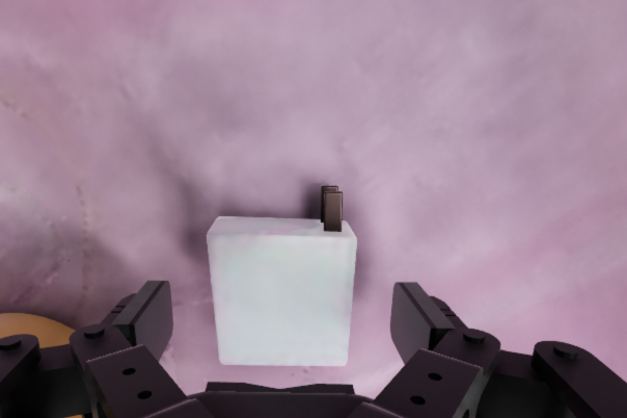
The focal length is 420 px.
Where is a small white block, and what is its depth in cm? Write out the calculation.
Pixel: (287, 263)
Edges: (281, 218), (281, 366)
Size in pixels = 366 - 218 = 148 px
Actual size ≈ 5.4 cm
Distance from the camera = focal length * actual size / size in pixels = 420 * 5.4 / 148 = 15.3 cm
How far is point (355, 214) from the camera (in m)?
0.164
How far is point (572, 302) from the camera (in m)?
0.171
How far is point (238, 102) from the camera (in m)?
0.154
